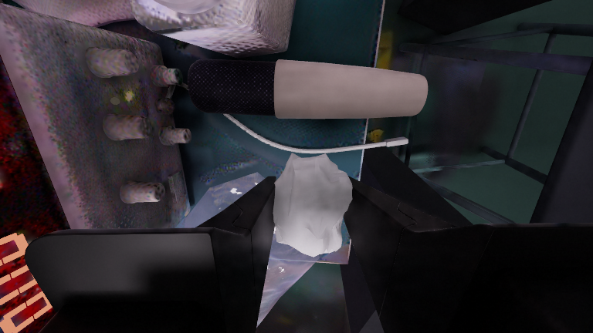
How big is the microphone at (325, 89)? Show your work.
True span ≈ 13.7 cm
Endpoints: (187, 88), (427, 90)
Apparent span = √((427 − 187)² + (90 − 88)²) = 240 px
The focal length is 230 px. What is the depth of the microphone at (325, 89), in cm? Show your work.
Distance = focal length × true span / apparent span = 230 × 13.7 / 240 = 13.1 cm
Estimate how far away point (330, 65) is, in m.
0.132
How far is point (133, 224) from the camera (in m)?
0.128
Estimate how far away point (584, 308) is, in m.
0.034
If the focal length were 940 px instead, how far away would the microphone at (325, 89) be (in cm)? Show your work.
Distance = focal length × true span / apparent span = 940 × 13.7 / 240 = 53.7 cm
